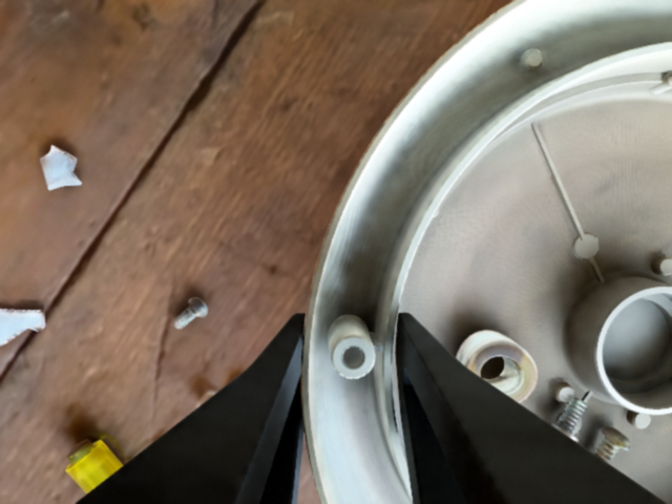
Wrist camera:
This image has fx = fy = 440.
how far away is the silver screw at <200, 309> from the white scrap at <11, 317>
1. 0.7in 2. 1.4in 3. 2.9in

3

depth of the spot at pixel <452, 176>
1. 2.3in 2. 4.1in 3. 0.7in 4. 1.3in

2

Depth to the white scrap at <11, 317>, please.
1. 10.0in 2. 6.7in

2

